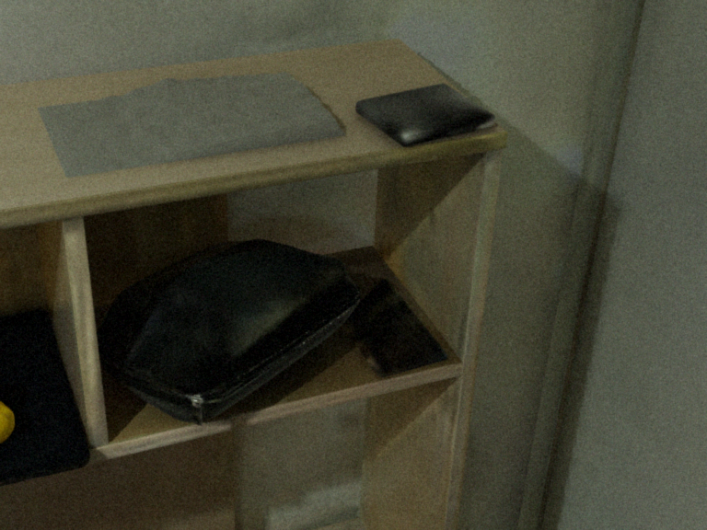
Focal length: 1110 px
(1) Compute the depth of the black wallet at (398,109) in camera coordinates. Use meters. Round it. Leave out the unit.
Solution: 1.04
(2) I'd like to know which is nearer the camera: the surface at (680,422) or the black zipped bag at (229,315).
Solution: black zipped bag at (229,315)
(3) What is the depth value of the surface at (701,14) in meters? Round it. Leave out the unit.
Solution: 1.28
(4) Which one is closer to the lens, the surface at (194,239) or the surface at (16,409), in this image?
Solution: surface at (16,409)
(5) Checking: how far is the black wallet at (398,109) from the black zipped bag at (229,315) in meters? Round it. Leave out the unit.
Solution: 0.25
